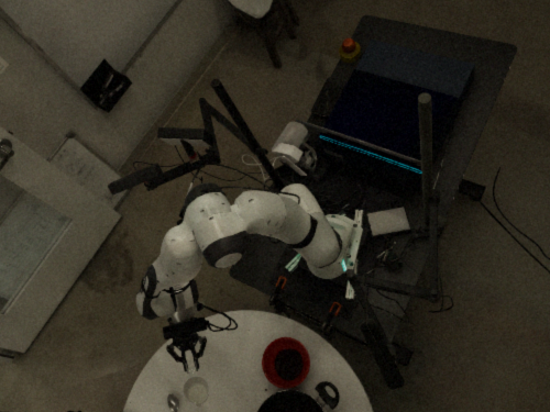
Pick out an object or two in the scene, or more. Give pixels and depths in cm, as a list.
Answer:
- translucent measuring cup (194, 396): 182.3 cm
- small white slab (398, 224): 190.5 cm
- chair (263, 6): 296.1 cm

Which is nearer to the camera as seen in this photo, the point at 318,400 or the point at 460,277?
the point at 318,400

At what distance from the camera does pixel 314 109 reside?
213.5 centimetres

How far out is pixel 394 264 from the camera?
1.813 m

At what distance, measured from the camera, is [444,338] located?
8.381 ft

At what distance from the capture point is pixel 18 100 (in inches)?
95.51

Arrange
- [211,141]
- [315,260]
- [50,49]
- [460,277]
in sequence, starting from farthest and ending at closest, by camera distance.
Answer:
[460,277] → [50,49] → [211,141] → [315,260]

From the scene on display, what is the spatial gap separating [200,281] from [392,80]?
148.0cm

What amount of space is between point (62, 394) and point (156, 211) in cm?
107.3

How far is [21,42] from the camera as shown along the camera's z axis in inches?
90.56

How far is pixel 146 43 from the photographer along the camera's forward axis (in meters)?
2.887

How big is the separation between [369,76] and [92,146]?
1.606 meters

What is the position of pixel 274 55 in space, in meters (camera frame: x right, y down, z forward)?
(-0.004, -0.869, 3.205)

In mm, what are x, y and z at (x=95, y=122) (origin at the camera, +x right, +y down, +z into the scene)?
(-946, -440, 2878)

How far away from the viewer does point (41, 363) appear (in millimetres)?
2981

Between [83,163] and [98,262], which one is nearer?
[83,163]

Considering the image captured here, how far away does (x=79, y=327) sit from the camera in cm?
300.2

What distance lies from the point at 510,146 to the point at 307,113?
104.2 centimetres
